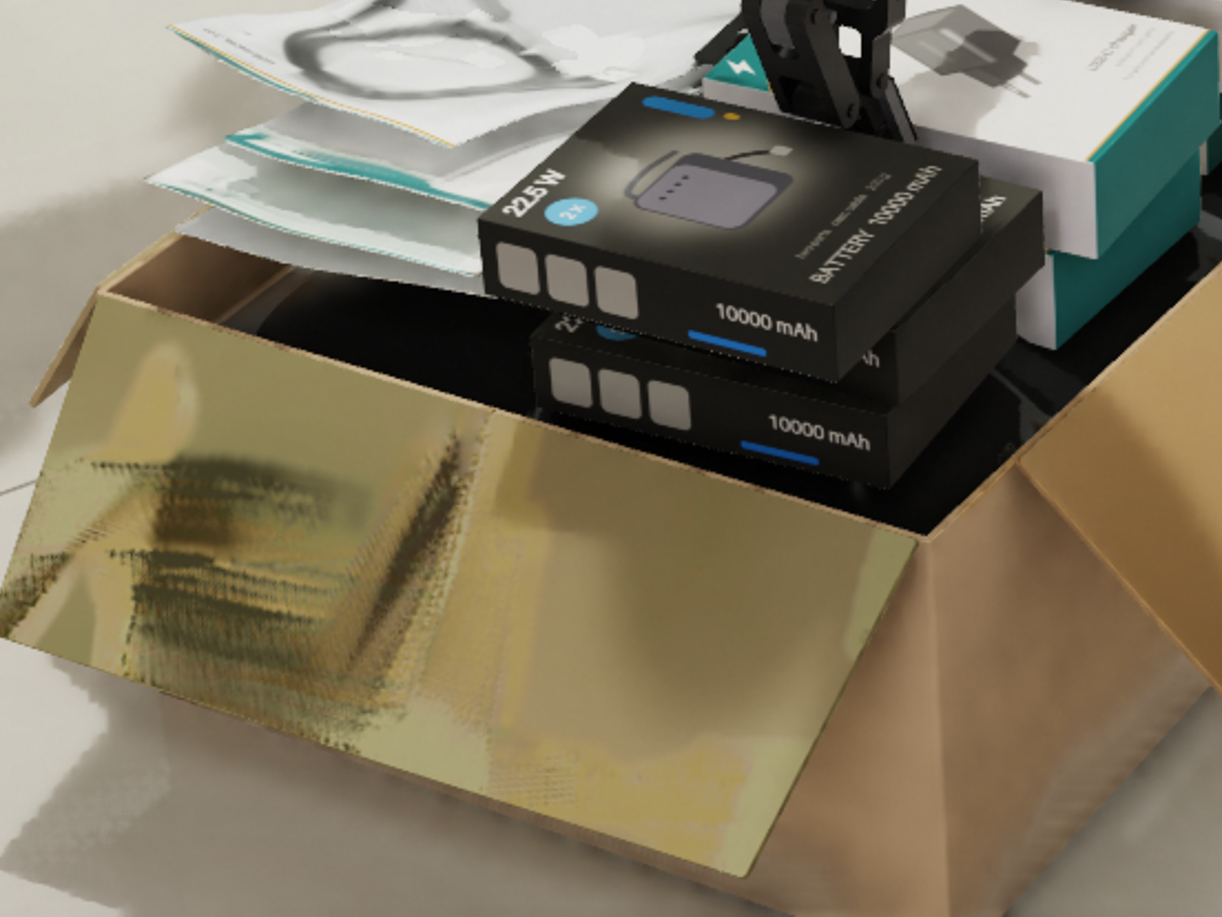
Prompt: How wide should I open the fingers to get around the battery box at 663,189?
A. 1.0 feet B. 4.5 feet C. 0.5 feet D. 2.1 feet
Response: C

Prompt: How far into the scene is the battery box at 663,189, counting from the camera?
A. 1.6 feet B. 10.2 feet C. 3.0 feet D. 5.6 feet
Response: D

